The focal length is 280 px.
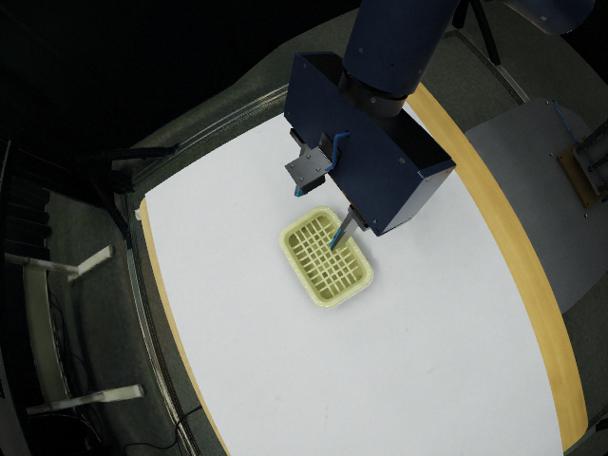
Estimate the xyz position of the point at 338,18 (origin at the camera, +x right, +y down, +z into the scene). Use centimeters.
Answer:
(20.4, -123.0, 134.9)

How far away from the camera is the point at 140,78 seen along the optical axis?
3.558ft

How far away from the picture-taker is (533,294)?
325mm

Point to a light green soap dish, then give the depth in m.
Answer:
(286, 232), 0.380 m

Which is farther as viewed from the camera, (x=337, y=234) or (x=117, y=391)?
(x=117, y=391)

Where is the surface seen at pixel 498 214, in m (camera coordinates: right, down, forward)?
(0.298, -0.021, 0.367)

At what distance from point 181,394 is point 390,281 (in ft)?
3.795

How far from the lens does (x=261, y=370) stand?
1.225ft

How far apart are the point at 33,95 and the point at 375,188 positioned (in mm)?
1594

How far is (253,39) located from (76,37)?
2.865 feet

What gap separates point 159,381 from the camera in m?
1.023

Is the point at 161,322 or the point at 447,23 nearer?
the point at 447,23

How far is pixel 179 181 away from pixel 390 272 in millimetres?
391

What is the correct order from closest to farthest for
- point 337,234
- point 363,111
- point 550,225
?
point 363,111 → point 337,234 → point 550,225

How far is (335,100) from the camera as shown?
0.660 feet

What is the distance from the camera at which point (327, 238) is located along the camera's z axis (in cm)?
39.6

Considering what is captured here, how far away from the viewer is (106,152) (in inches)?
41.60

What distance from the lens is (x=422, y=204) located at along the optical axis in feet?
0.698
